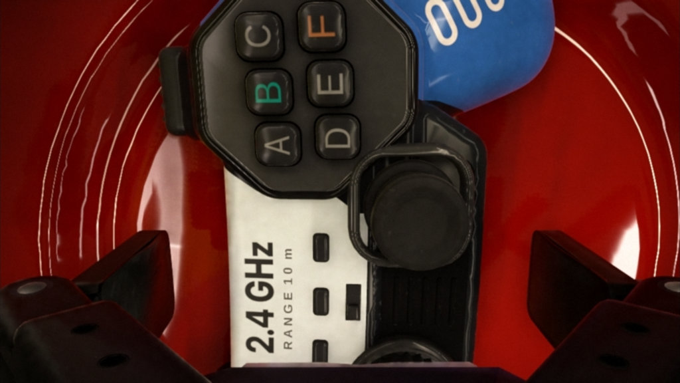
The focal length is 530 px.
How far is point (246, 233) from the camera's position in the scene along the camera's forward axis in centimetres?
11.6

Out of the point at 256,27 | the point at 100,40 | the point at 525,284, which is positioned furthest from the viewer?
the point at 525,284

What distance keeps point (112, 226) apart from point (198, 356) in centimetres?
4.6

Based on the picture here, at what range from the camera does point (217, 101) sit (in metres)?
0.11

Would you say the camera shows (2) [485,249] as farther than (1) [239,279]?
Yes

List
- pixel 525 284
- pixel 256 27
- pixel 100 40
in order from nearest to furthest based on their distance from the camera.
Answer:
1. pixel 256 27
2. pixel 100 40
3. pixel 525 284

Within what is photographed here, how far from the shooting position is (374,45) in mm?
105

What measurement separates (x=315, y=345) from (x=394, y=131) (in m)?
0.05

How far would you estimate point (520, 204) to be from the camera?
15.1 centimetres

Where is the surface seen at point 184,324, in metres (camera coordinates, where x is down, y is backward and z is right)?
(0.040, -0.159, -0.046)

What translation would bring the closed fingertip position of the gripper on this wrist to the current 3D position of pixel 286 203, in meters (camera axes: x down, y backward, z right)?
(-0.013, 0.027, -0.014)

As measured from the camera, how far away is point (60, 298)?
7.7 cm

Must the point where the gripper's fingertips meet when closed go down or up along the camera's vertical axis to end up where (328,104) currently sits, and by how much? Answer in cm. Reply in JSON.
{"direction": "up", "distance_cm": 3.3}

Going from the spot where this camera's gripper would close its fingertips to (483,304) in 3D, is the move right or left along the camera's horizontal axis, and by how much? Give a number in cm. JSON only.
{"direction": "right", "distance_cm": 4.0}

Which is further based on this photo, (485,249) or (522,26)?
(485,249)

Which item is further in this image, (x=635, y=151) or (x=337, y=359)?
(x=635, y=151)

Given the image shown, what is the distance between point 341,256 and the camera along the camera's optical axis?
0.380 ft

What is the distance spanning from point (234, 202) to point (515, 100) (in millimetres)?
83

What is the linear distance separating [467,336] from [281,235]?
0.158 ft

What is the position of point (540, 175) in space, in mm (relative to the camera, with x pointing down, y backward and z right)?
(-5, -150, 57)

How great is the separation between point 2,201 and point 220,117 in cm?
7.1

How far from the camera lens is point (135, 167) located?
150 mm

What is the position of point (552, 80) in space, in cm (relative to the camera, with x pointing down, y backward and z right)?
(-3.0, -14.7, 5.9)

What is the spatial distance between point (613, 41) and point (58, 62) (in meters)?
0.14

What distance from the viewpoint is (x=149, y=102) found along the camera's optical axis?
14.6 centimetres

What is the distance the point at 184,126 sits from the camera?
11.8 centimetres

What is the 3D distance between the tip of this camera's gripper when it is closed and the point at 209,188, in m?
0.04
